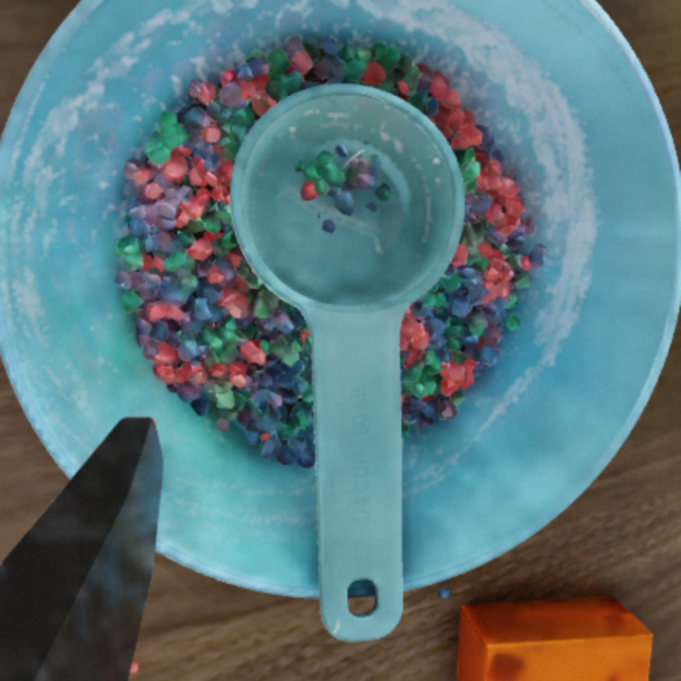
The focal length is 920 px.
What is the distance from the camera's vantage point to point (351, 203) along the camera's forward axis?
0.270 meters

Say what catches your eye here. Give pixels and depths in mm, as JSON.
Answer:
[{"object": "blue measuring cup", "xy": [383, 244], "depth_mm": 271}, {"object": "blue bowl", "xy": [48, 257], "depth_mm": 233}, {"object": "orange block", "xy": [522, 678], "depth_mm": 300}]

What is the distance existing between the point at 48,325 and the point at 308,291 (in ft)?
0.233

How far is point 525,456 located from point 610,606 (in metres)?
0.097

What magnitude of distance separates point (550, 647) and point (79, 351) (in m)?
0.179

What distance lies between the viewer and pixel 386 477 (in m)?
0.238

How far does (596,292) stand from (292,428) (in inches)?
3.89

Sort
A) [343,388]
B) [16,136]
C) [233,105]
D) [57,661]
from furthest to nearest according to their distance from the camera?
[233,105]
[343,388]
[16,136]
[57,661]

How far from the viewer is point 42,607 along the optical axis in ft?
0.311

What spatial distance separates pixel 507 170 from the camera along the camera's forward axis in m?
0.280

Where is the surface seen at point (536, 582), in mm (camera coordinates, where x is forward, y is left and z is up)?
(329, -71, -87)

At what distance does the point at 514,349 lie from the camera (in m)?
0.285

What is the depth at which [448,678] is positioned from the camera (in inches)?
12.97

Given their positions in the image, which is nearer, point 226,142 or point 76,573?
point 76,573

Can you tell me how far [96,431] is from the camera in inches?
9.33

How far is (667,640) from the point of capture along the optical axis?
34.3 centimetres

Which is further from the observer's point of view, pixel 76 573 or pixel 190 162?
pixel 190 162

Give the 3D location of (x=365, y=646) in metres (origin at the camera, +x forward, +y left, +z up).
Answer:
(0.321, -0.009, -0.107)
